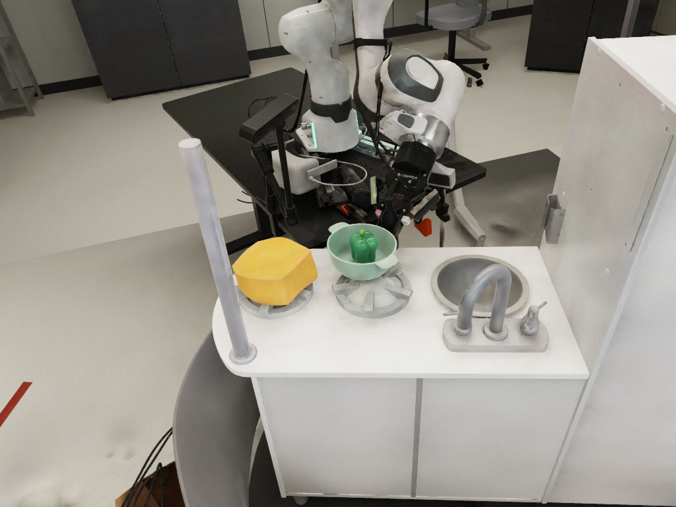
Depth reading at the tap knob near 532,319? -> 0.751 m
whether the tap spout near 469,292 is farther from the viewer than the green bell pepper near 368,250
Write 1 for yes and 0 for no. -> 0
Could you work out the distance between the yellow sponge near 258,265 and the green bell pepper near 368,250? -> 0.185 m
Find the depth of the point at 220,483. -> 0.820 m
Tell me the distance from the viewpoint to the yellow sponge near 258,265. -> 0.850 m
